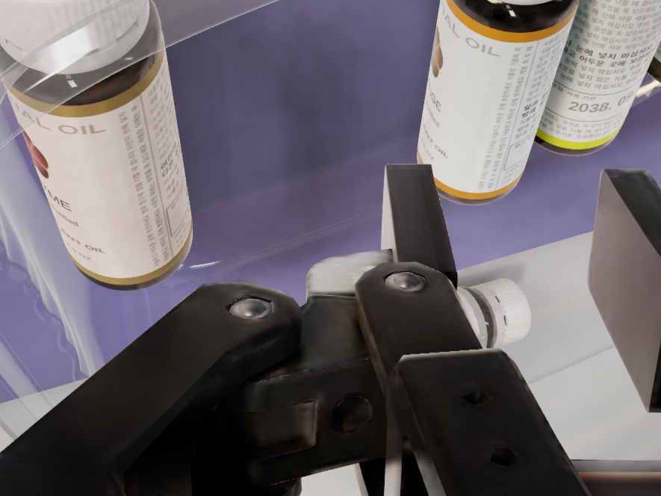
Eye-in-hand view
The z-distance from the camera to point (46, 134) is 0.153 m.
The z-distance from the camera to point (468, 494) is 0.085 m.
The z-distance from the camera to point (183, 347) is 0.113 m.
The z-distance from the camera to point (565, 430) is 0.617 m.
